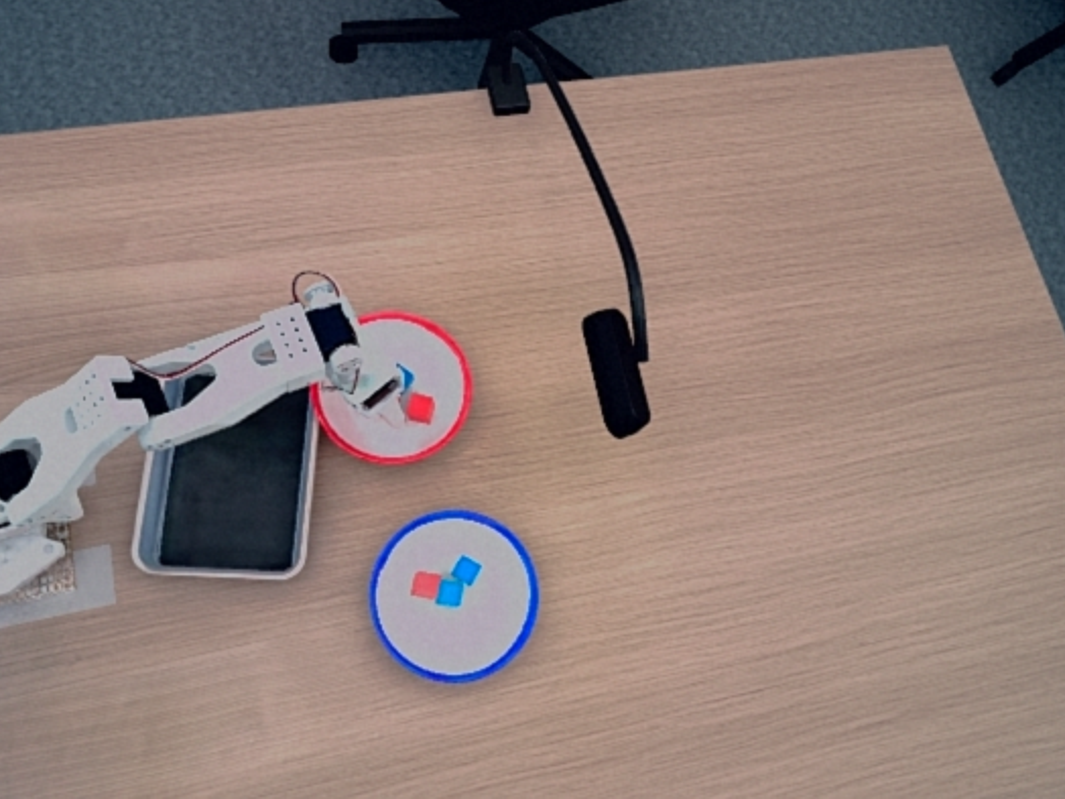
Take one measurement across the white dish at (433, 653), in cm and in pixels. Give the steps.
Actual size ≈ 14.1 cm
Edges: (454, 510), (454, 683)
Size in the image = 683 - 510 = 173 px
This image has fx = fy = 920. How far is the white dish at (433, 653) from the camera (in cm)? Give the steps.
Distance = focal length × actual size / size in the image = 920 × 14.1 / 173 = 75.0 cm
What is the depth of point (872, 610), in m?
0.849
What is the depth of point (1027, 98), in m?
2.041
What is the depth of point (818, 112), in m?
1.017
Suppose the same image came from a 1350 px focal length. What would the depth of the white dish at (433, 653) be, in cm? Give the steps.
Distance = focal length × actual size / size in the image = 1350 × 14.1 / 173 = 110.0 cm
